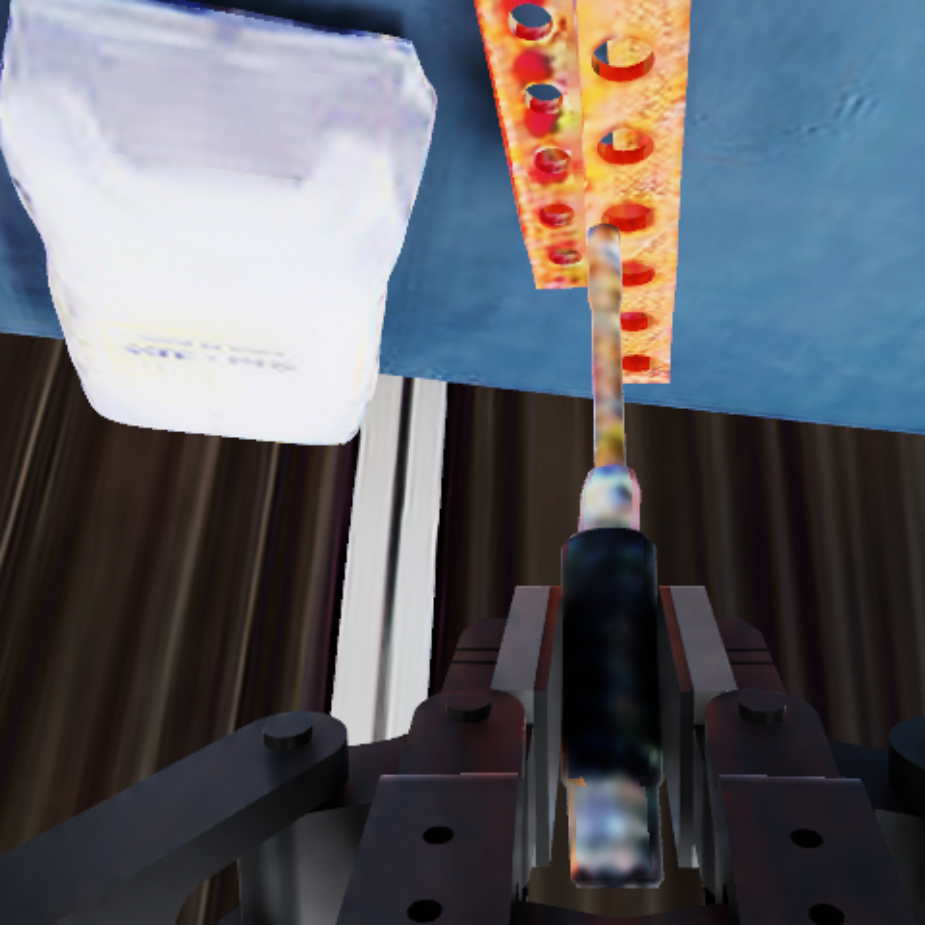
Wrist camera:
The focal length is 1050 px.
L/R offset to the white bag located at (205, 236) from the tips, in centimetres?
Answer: 12.0cm left
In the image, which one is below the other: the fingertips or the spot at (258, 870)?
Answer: the spot at (258, 870)
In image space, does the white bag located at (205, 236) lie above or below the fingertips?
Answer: above
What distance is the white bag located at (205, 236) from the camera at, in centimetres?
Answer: 31.5cm
